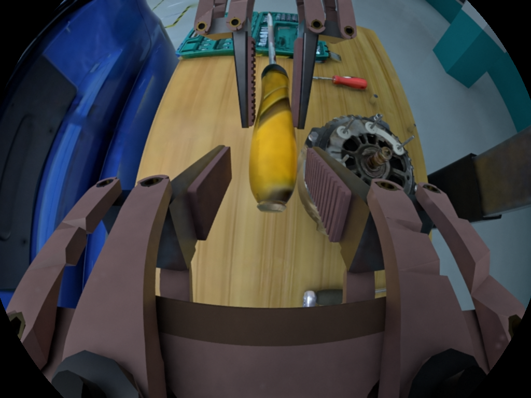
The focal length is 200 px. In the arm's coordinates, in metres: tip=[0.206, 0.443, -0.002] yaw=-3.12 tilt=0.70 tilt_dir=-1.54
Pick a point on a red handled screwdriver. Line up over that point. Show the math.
Red handled screwdriver: at (357, 83)
Where the gripper would land: (268, 175)
Error right in the image ≈ 0.193 m
Error up in the image ≈ 0.279 m
Image right, in the arm's axes = (cos(yaw), sin(yaw)) = (cos(-3.12), sin(-3.12)) = (-1.000, -0.022)
Image up, in the arm's axes = (-sin(yaw), cos(yaw)) = (0.022, -1.000)
Move = error right * image right + error up * image up = 0.193 * (-1.000, -0.022) + 0.279 * (0.022, -1.000) = (-0.187, -0.283) m
Goal = tip + move = (0.206, 0.443) + (-0.187, -0.283) = (0.019, 0.160) m
Distance to move = sqrt((-0.187)^2 + (-0.283)^2) = 0.339 m
Lined up to begin with (within 0.02 m)? 0.339 >= 0.02, so no
